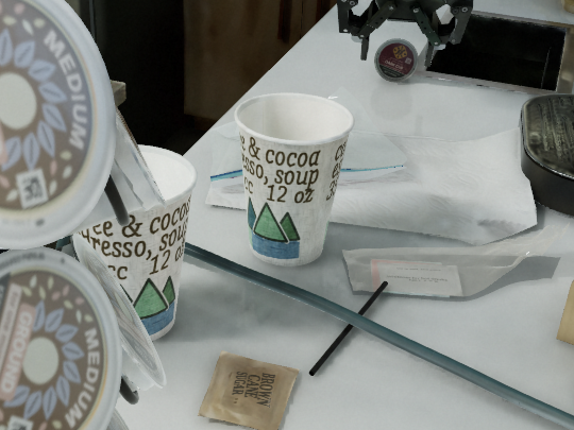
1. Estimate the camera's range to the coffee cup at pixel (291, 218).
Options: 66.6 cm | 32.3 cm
66.6 cm
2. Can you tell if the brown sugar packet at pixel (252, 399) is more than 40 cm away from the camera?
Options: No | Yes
Yes
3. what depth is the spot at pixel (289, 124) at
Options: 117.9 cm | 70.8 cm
70.8 cm
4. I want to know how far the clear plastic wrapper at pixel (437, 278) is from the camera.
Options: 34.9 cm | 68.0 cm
68.0 cm
